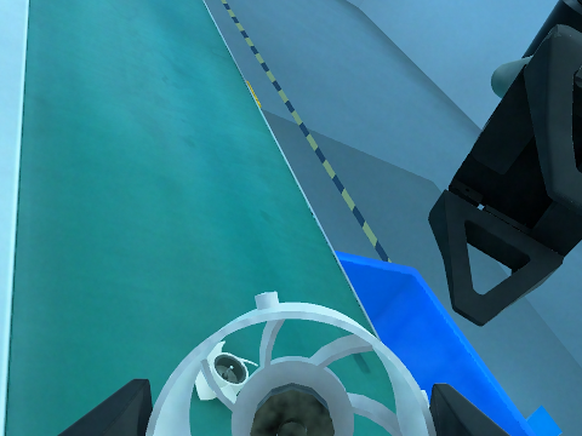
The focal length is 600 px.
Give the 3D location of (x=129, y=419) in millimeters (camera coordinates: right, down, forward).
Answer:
(-26, 33, 98)

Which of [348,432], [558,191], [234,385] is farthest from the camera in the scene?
[234,385]

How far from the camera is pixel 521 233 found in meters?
0.299

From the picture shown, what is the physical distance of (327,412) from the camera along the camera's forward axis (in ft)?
0.392

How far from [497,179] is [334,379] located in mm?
219

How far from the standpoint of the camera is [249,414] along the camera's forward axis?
12.7 centimetres

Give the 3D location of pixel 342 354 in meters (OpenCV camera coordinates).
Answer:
(0.011, 0.029, 0.129)

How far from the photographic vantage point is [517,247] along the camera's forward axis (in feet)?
0.950

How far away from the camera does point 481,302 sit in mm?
255

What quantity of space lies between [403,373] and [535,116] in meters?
0.159

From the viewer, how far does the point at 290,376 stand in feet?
0.420

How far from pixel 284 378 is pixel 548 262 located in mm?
205

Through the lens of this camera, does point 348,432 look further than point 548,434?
No

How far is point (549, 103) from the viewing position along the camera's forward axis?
0.221 meters

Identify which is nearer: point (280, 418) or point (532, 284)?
point (280, 418)

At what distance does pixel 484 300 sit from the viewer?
256mm

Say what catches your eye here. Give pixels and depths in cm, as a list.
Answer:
- white fan housing (278, 407): 12.0 cm
